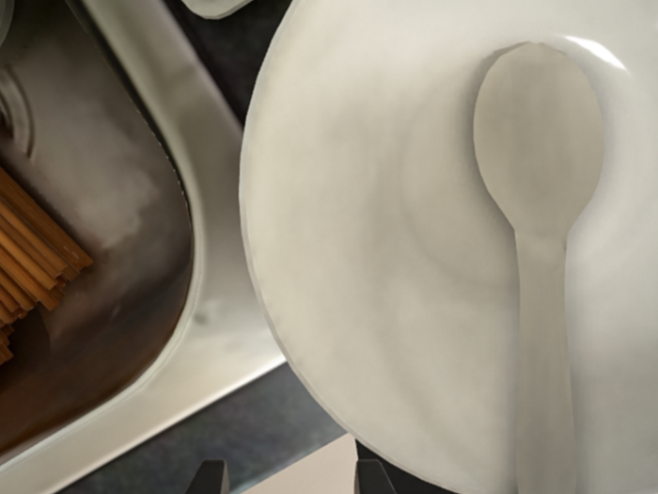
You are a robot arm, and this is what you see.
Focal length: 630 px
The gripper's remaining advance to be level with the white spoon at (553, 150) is 0.091 m.
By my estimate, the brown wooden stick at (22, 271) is 0.358 m from the camera.
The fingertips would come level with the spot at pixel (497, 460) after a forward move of 0.029 m.
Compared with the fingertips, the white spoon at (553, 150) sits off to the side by 0.073 m to the right.
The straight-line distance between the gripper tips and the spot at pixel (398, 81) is 0.111 m.
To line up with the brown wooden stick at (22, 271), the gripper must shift left.
